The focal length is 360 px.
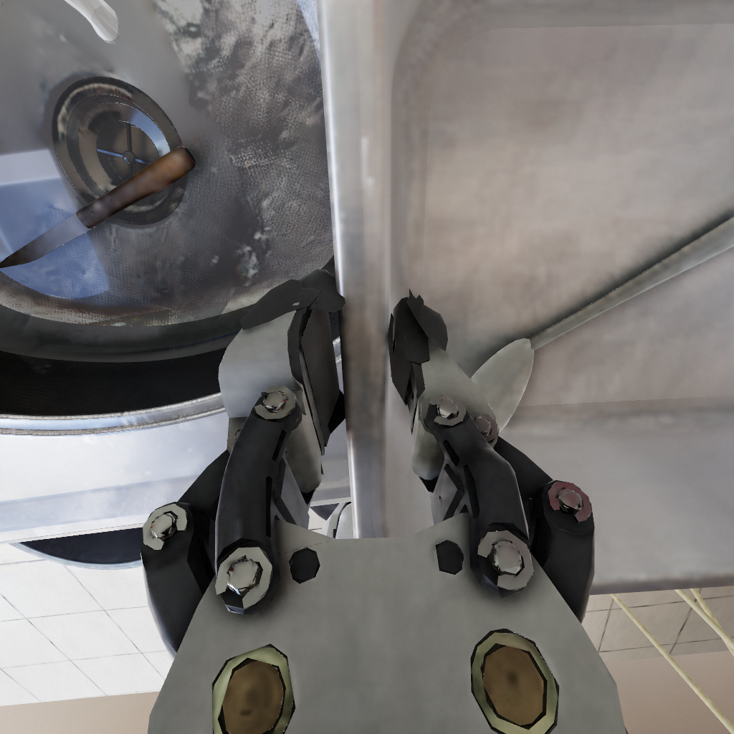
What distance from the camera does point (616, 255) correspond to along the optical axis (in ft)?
0.61

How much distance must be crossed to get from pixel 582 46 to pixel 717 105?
0.229ft

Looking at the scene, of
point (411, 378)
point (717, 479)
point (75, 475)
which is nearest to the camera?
point (411, 378)

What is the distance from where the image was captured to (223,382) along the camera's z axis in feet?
0.27

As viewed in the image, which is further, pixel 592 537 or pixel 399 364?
pixel 399 364

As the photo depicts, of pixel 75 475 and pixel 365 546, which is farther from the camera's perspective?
pixel 75 475

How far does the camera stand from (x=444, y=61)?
14.6 centimetres

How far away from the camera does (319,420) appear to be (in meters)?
0.12

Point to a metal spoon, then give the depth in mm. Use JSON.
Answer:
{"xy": [509, 389], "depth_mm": 207}

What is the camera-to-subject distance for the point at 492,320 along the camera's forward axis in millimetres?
200

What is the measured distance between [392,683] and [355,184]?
93mm

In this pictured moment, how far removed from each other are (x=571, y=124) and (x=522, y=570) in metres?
0.18

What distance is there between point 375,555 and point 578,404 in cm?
21.5

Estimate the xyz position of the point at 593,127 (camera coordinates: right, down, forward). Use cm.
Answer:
(10.1, -10.7, 15.9)

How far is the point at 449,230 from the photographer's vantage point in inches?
6.95

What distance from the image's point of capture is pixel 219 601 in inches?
2.36

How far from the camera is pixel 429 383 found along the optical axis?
0.324 ft

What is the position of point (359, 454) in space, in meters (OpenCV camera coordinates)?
(-0.002, 0.029, 0.117)

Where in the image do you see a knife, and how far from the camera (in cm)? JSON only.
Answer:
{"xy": [129, 190], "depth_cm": 27.8}
